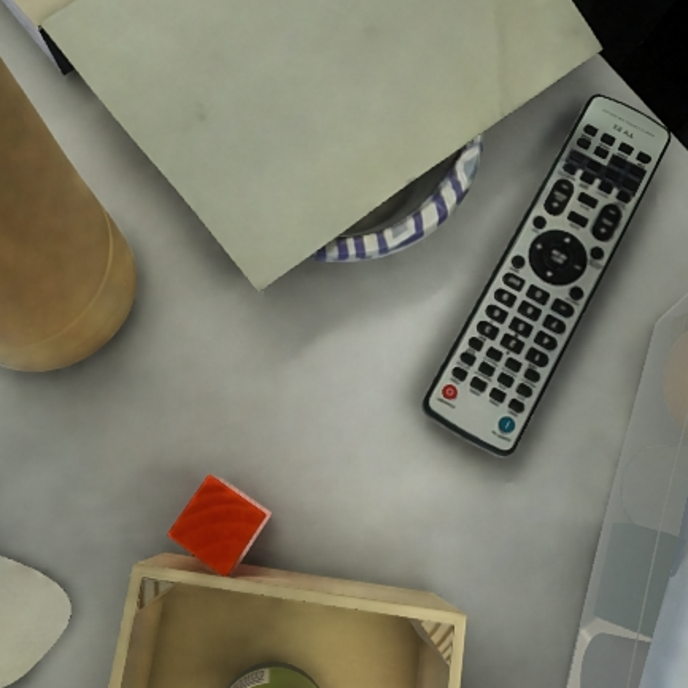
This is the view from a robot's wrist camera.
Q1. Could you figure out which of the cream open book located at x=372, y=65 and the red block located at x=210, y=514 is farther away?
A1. cream open book

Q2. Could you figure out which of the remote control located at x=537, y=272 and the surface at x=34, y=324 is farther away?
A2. remote control located at x=537, y=272

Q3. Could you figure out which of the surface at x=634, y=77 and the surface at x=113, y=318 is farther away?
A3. surface at x=634, y=77

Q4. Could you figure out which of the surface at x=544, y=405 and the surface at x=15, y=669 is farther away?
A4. surface at x=544, y=405

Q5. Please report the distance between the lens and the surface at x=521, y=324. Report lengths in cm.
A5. 32.6

